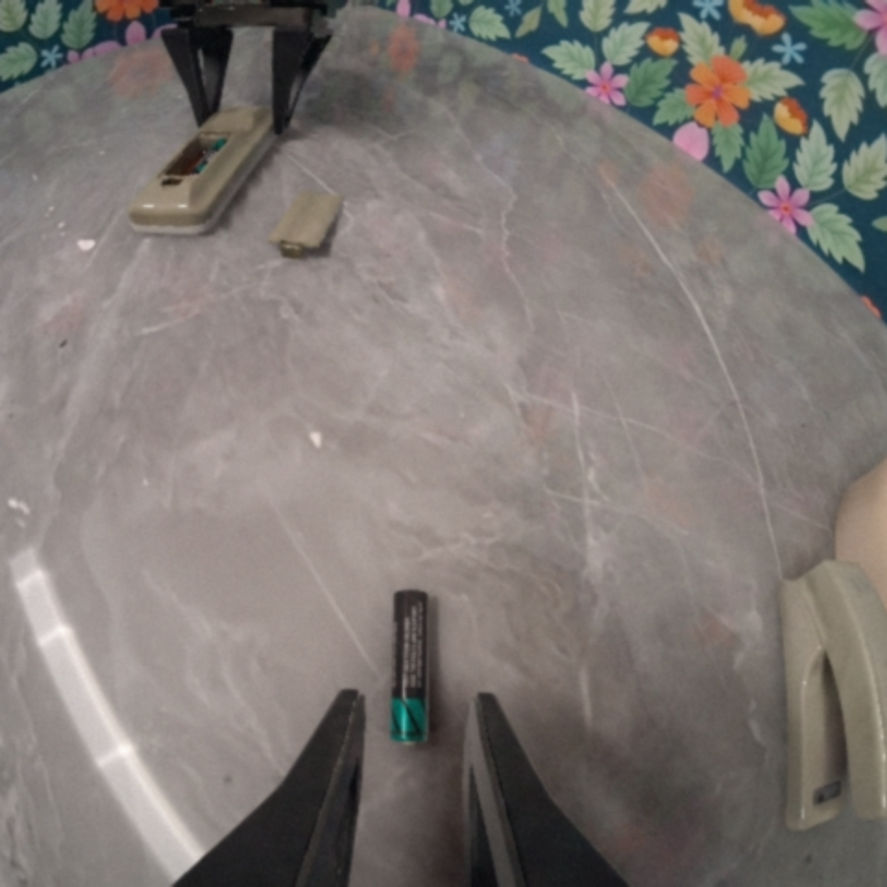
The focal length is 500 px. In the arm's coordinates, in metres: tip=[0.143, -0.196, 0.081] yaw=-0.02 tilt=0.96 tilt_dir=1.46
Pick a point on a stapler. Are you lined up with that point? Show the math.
Stapler: at (860, 647)
Going straight down, the gripper lands at: (399, 713)
Gap right in the image ~ 0.151 m
Gap up in the image ~ 0.005 m
Image right, in the arm's axes = (cos(yaw), sin(yaw)) = (cos(-0.02), sin(-0.02)) = (1.000, -0.020)
Image up, in the arm's axes = (-sin(yaw), cos(yaw)) = (0.020, 1.000)
Move = gap right * image right + gap up * image up = 0.151 * (1.000, -0.020) + 0.005 * (0.020, 1.000) = (0.151, 0.002) m
New position = tip + move = (0.143, -0.196) + (0.151, 0.002) = (0.294, -0.194) m
Distance to move = sqrt(0.151**2 + 0.002**2) = 0.151 m
Lined up (within 0.02 m)? 0.151 >= 0.02, so no
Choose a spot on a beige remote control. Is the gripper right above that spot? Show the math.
Beige remote control: at (239, 124)
Going straight down, the gripper lands at: (399, 713)
Gap right in the image ~ -0.118 m
Gap up in the image ~ 0.288 m
Image right, in the arm's axes = (cos(yaw), sin(yaw)) = (cos(-0.02), sin(-0.02)) = (1.000, -0.020)
Image up, in the arm's axes = (-sin(yaw), cos(yaw)) = (0.020, 1.000)
Move = gap right * image right + gap up * image up = -0.118 * (1.000, -0.020) + 0.288 * (0.020, 1.000) = (-0.112, 0.290) m
New position = tip + move = (0.143, -0.196) + (-0.112, 0.290) = (0.031, 0.094) m
Distance to move = sqrt((-0.112)**2 + 0.290**2) = 0.311 m
Lined up (within 0.02 m)? 0.311 >= 0.02, so no
